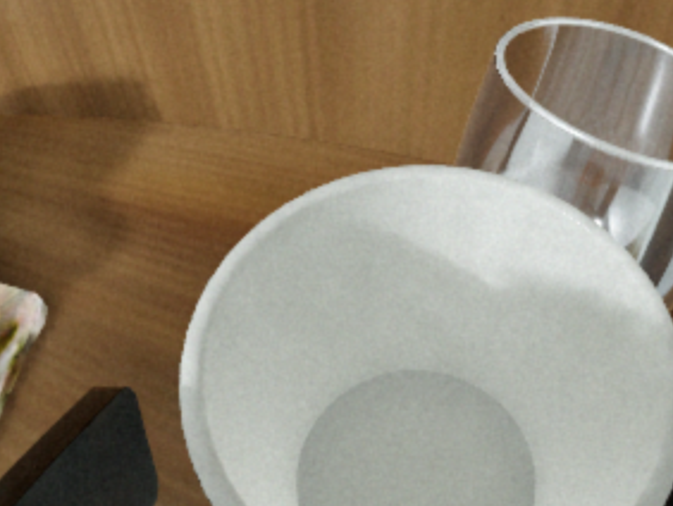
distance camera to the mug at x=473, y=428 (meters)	0.146
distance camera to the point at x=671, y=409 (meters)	0.062
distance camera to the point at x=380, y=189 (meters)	0.097
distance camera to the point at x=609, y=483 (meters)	0.073
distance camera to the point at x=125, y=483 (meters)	0.066
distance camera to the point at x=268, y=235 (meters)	0.089
